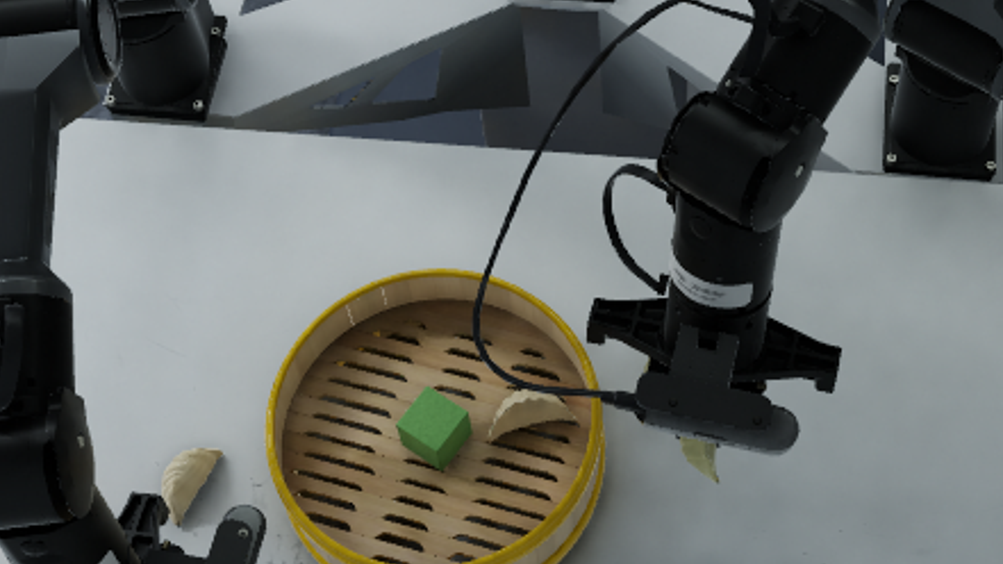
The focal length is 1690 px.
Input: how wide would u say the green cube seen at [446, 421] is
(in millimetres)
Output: 42 millimeters
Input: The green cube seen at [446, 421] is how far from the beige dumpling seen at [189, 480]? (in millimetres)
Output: 181 millimeters
